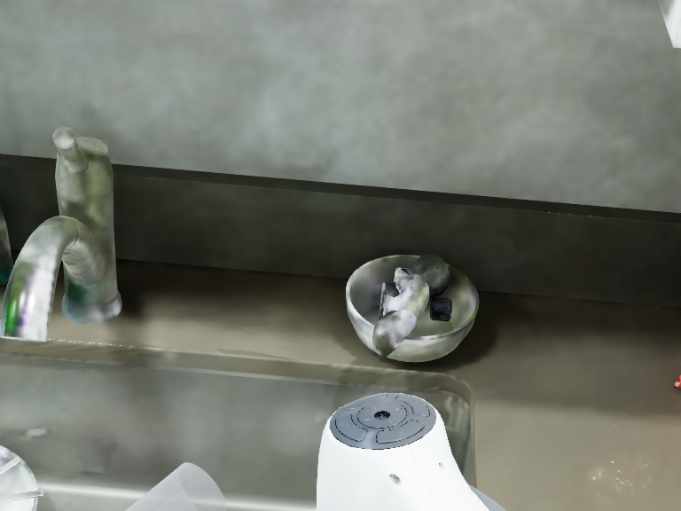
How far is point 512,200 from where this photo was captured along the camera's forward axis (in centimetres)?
126.9

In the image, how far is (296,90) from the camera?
1.22m

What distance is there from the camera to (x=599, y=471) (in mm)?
1122

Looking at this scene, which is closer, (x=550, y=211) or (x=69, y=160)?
(x=69, y=160)

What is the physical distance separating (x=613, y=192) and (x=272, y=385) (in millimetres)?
379

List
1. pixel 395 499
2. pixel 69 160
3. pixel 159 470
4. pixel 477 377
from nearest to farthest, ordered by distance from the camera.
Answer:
pixel 395 499
pixel 69 160
pixel 477 377
pixel 159 470

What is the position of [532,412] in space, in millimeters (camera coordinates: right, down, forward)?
(174, 142, 1177)

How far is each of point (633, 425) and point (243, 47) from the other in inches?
19.49

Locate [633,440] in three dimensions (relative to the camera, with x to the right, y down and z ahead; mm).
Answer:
(262, 165, 1156)

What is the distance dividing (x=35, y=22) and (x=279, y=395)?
0.41 metres

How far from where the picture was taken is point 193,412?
1.25 meters

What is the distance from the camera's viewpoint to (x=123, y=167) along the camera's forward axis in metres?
1.27

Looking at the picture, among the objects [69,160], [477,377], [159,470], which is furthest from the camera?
[159,470]

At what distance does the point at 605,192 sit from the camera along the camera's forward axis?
49.67 inches

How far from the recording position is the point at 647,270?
4.231 ft

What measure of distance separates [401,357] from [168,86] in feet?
1.10

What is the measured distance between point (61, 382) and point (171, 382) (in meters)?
0.11

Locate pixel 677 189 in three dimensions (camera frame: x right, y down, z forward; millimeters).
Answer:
(326, -64, 1255)

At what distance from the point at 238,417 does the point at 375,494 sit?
18.06 inches

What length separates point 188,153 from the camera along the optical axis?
49.77 inches

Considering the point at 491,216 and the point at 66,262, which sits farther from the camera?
the point at 491,216

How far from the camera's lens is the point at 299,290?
1.30m

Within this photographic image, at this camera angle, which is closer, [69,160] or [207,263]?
[69,160]
